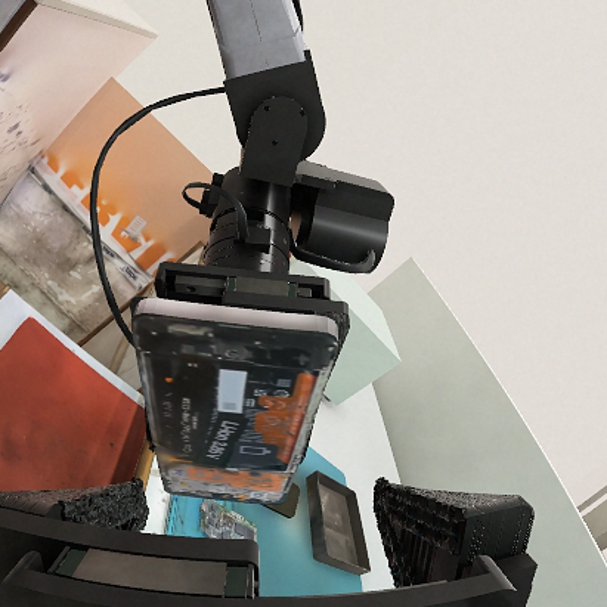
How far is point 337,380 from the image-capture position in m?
0.715

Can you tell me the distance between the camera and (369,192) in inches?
12.17

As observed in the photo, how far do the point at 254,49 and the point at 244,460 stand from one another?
0.767 ft

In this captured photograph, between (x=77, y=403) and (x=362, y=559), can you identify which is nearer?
(x=77, y=403)

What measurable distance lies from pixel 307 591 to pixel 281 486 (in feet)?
0.748

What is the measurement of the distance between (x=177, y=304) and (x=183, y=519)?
261 millimetres

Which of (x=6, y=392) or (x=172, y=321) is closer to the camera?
(x=172, y=321)

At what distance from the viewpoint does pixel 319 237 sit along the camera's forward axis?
12.25 inches

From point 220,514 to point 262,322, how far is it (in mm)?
289

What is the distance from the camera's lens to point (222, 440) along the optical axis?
0.205 meters

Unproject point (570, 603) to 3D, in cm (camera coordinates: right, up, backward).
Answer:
(33.8, -38.0, -40.1)

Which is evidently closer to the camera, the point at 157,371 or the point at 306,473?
the point at 157,371

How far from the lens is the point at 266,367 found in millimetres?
165

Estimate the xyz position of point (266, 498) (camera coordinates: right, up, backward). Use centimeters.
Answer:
(-2.1, -12.1, -25.7)

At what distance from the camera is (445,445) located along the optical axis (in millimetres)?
745

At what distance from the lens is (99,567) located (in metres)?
0.071

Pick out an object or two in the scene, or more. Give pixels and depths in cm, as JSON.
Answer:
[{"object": "dark tray", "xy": [337, 539], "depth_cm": 47.9}]

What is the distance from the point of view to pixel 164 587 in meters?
0.069
